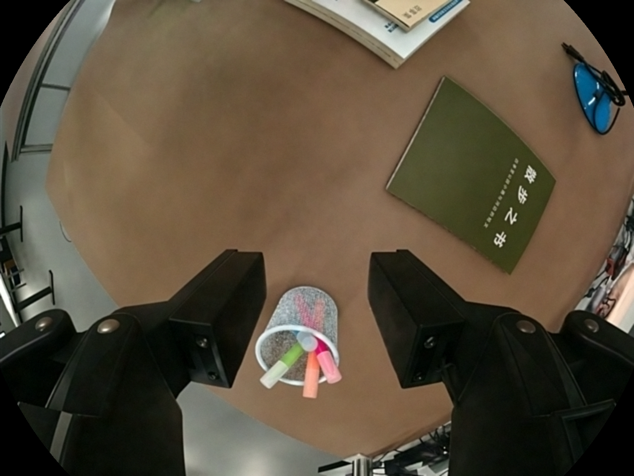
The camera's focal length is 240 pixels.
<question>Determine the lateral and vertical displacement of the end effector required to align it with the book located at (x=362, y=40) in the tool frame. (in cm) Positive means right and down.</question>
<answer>(5.5, -21.5)</answer>
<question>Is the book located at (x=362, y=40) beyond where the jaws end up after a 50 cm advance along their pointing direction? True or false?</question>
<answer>False.</answer>
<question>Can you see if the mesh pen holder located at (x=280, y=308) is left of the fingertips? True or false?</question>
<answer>True.</answer>
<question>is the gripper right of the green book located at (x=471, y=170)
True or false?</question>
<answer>False.</answer>
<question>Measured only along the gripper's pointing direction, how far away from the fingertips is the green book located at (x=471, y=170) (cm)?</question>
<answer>17.1</answer>
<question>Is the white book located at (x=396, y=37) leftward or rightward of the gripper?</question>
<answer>right</answer>
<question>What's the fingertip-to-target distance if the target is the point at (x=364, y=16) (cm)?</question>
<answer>29.0</answer>
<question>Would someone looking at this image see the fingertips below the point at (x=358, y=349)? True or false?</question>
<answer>False.</answer>
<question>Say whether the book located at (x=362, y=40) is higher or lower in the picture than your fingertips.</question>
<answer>Higher.</answer>
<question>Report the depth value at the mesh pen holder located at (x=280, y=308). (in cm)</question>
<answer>27.2</answer>
